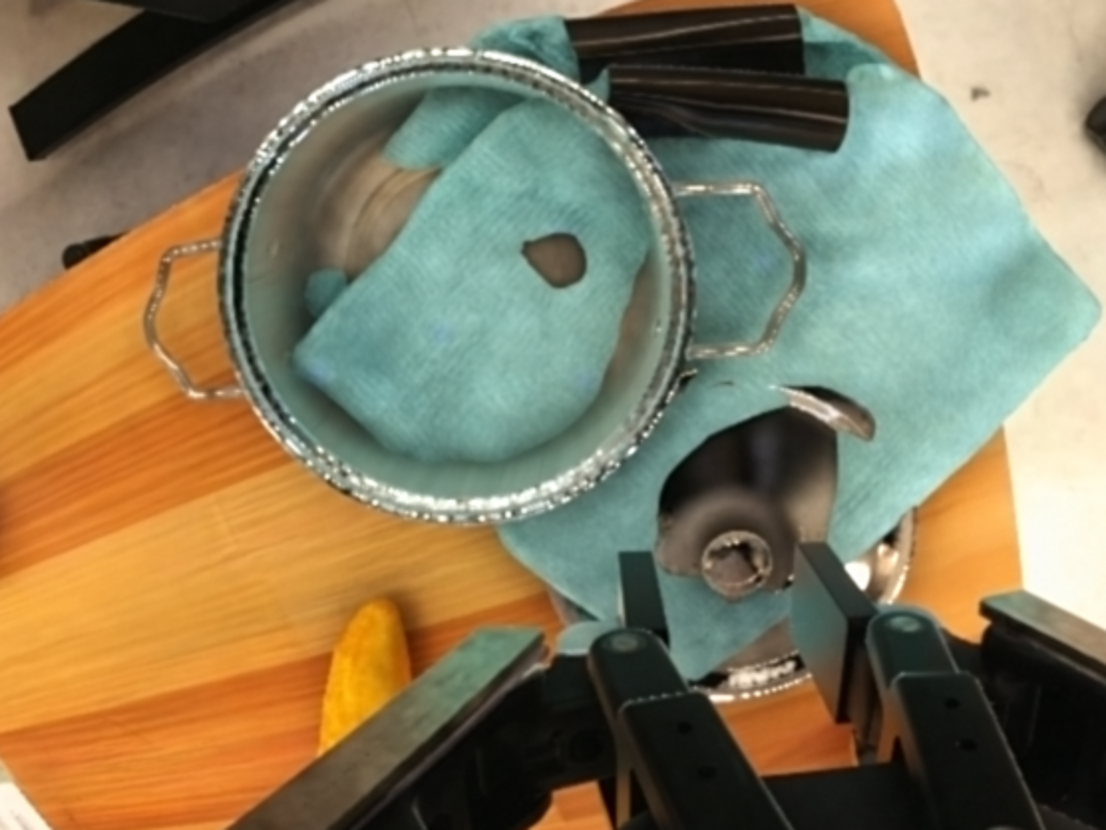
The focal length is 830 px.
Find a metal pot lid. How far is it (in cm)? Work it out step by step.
Location: (762, 480)
Opposite edges: (710, 586), (803, 386)
Size in pixels = sqrt((803 - 710)^2 + (586 - 386)^2) = 221 px
Real size ≈ 5.4 cm
Distance from the camera = focal length * real size / size in pixels = 830 * 5.4 / 221 = 20.3 cm
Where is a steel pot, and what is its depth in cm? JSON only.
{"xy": [351, 217], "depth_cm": 18.4}
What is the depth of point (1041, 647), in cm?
10.8
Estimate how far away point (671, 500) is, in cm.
20.3
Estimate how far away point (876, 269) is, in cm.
17.3
